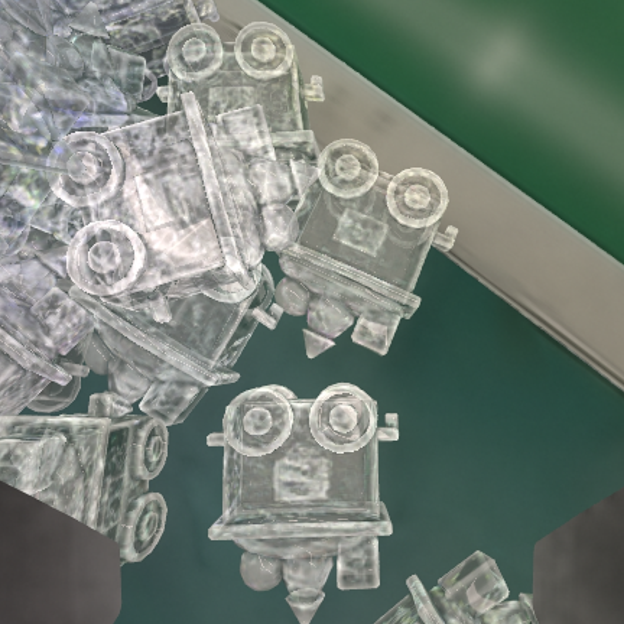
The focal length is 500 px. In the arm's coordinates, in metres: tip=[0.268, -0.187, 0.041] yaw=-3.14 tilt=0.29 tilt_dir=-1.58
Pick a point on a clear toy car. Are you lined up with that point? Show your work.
Clear toy car: pixel (286, 517)
Spot straight below the gripper: (335, 485)
Error right in the image ≈ -0.015 m
Error up in the image ≈ -0.009 m
Image right, in the arm's axes = (cos(yaw), sin(yaw)) = (cos(-3.14), sin(-3.14)) = (-1.000, -0.002)
Image up, in the arm's axes = (-sin(yaw), cos(yaw)) = (0.002, -1.000)
Move = error right × image right + error up × image up = -0.015 × (-1.000, -0.002) + (-0.009) × (0.002, -1.000) = (0.015, 0.009) m
New position = tip + move = (0.268, -0.187) + (0.015, 0.009) = (0.283, -0.178) m
Distance to move = √(0.015² + 0.009²) = 0.017 m
Lined up (within 0.02 m)? 0.017 < 0.02, so yes
